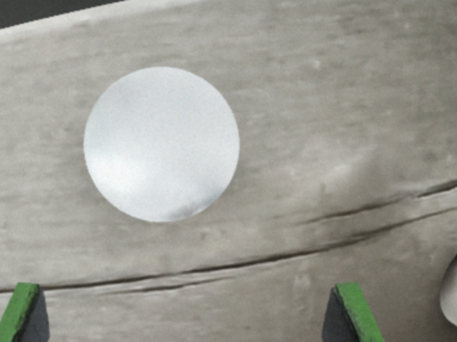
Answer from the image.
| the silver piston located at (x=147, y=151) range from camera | 19.6 centimetres |
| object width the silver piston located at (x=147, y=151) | 6.9 centimetres |
